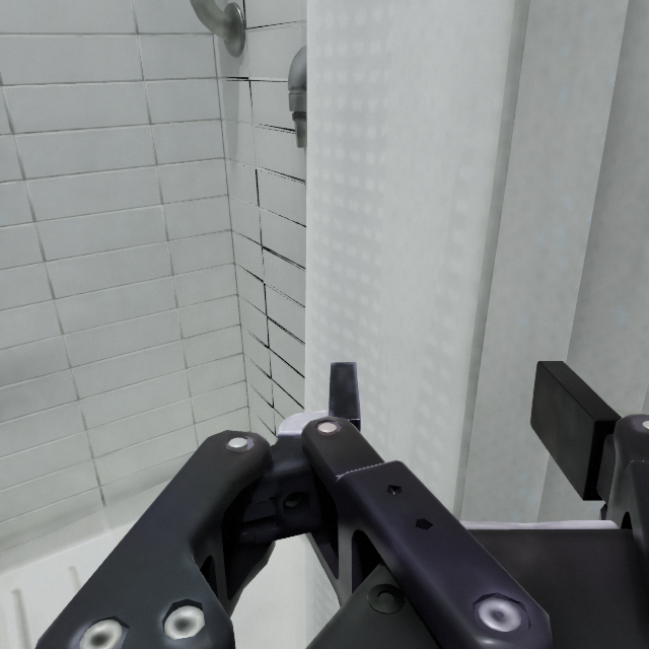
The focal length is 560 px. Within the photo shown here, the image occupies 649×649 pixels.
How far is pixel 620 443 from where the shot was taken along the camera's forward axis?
11.2 cm

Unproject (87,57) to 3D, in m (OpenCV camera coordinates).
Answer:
(-0.399, -0.450, 0.947)

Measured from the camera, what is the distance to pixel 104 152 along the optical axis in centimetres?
101.2

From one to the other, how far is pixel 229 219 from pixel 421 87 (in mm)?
1047

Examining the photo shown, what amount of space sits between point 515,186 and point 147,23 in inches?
38.29

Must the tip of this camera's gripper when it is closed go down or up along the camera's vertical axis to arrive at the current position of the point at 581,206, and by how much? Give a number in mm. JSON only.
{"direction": "up", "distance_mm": 64}

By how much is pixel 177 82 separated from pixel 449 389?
101.9 cm

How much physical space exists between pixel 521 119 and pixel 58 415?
114.1cm

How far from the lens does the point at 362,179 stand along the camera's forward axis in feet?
0.704

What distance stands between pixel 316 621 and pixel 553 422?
0.794 ft

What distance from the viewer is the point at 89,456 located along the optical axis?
1203 mm

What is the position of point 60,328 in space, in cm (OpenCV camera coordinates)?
(-50.7, 0.7, 107.8)

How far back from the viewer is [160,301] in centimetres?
116.6

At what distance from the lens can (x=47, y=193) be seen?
0.985 metres

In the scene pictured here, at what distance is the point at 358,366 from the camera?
0.796ft

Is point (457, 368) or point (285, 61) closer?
point (457, 368)

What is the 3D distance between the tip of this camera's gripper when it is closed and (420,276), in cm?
4.2

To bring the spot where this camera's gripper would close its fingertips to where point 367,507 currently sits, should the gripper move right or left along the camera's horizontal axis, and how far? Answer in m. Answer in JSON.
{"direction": "left", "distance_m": 0.028}

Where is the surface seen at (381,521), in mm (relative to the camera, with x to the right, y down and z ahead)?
(9, 29, 84)

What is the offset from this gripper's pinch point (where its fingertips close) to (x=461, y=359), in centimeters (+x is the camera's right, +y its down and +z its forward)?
(0.8, -0.9, 0.8)

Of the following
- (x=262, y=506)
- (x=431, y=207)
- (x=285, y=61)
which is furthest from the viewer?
(x=285, y=61)

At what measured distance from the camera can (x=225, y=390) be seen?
52.34 inches

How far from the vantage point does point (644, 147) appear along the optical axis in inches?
9.11

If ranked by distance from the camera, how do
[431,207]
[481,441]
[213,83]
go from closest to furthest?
[431,207] → [481,441] → [213,83]

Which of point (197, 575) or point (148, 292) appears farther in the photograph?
point (148, 292)

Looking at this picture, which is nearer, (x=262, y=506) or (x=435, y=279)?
(x=262, y=506)

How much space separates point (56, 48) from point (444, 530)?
1.068 m
